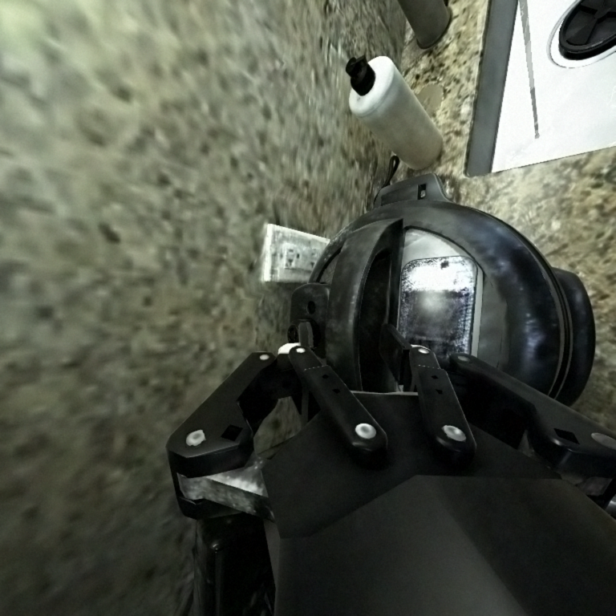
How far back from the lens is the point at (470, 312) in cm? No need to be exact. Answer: It's roughly 16 centimeters from the lens.
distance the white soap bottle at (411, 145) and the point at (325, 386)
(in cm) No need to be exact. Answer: It comes to 40 centimeters.
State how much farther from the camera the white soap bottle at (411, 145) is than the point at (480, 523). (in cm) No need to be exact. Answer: That's about 32 centimeters.
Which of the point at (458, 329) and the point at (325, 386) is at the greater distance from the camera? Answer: The point at (458, 329).
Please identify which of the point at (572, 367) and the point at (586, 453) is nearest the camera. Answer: The point at (586, 453) is in front.
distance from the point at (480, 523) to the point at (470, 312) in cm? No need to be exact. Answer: About 16 centimeters.
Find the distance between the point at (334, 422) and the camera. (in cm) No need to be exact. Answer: It's roughly 7 centimeters from the lens.
